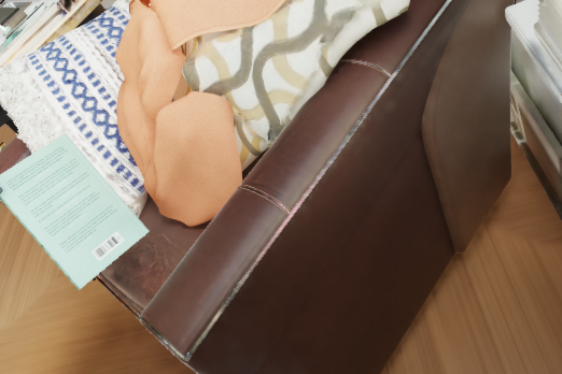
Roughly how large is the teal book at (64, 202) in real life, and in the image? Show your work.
Actual span ≈ 23.6 cm
Edge pixels: (26, 158), (114, 260)
Span in pixels = sqrt((114 - 26)^2 + (260 - 158)^2) = 135 px
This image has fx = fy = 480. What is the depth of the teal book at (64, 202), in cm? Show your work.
Distance from the camera = focal length * actual span / span in pixels = 480 * 23.6 / 135 = 83.9 cm
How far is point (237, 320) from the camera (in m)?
0.63
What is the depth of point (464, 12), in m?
0.78
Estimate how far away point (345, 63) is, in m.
0.74
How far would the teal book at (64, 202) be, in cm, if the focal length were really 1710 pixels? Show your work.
Distance from the camera = focal length * actual span / span in pixels = 1710 * 23.6 / 135 = 298.9 cm
